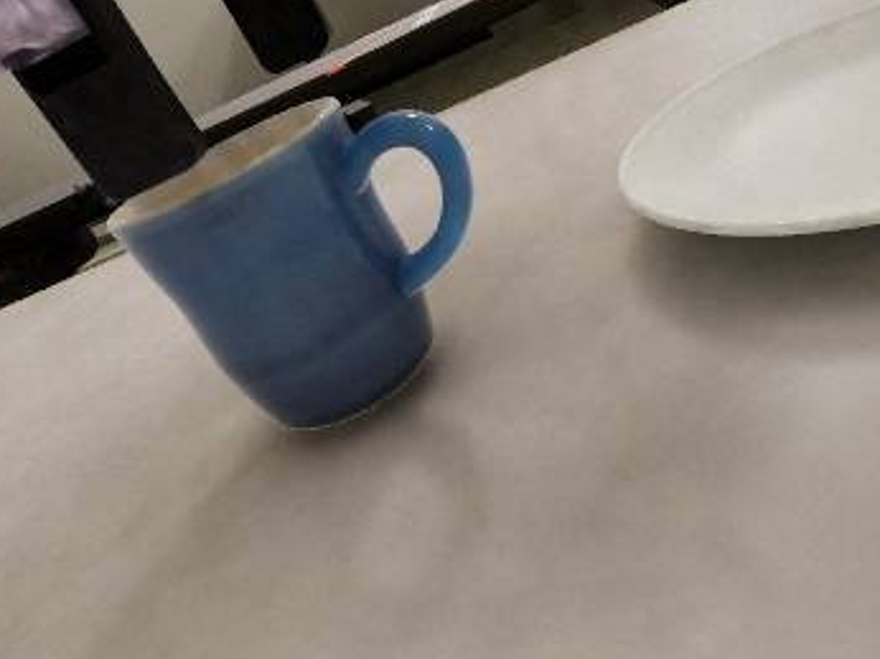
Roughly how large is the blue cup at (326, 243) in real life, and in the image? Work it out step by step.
Actual span ≈ 7.9 cm
Endpoints: (200, 343), (459, 140)
Span in pixels = √((459 - 200)² + (343 - 140)²) = 329 px
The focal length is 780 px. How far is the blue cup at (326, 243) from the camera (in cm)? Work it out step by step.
Distance = focal length · actual span / span in pixels = 780 · 7.9 / 329 = 18.7 cm
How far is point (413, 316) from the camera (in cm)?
20.1
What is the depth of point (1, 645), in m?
0.185
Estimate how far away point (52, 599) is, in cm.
19.3
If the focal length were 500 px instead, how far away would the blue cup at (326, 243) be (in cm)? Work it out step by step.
Distance = focal length · actual span / span in pixels = 500 · 7.9 / 329 = 12.0 cm
